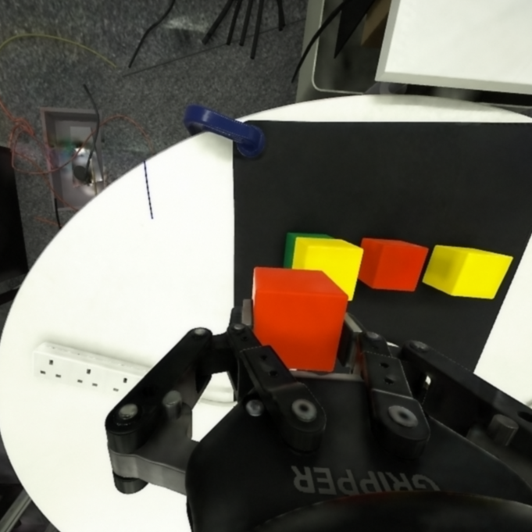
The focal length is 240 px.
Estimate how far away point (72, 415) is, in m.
0.418
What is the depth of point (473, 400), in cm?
8.3
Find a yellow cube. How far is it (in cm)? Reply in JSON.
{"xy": [462, 263], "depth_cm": 26.5}
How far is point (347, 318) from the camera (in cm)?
13.7
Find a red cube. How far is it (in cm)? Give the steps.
Position in the image: (396, 272)
Edges: (389, 289), (395, 240)
Apparent size = √((395 - 389)² + (289 - 240)²) = 49 px
True size ≈ 5.9 cm
Distance = focal length · true size / apparent size = 240 · 5.9 / 49 = 28.9 cm
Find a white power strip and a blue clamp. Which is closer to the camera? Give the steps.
White power strip: pixel (95, 371), depth ≈ 35.6 cm
Blue clamp: pixel (251, 146), depth ≈ 26.3 cm
Depths: 26.3 < 35.6
Closer to the camera: blue clamp
